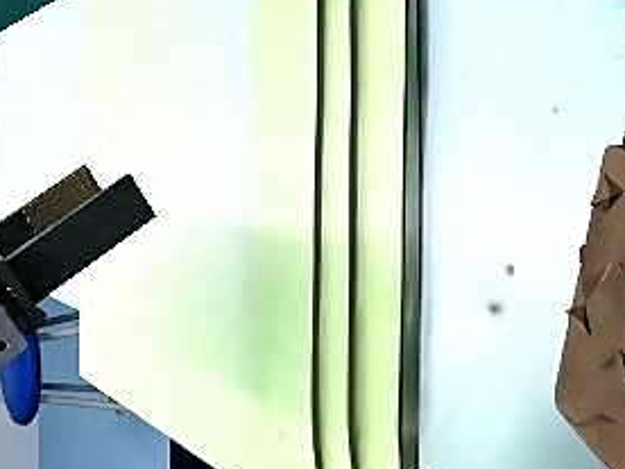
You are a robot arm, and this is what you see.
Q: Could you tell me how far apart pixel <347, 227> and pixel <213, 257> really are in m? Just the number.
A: 0.158
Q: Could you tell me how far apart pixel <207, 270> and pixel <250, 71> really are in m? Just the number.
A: 0.140
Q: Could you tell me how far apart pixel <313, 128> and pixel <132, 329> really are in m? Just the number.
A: 0.326
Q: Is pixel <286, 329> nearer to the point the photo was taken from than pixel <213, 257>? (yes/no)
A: yes
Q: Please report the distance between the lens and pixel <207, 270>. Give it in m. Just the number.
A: 0.670
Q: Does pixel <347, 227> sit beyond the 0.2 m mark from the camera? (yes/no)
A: yes
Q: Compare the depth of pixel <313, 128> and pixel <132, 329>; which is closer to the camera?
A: pixel <313, 128>
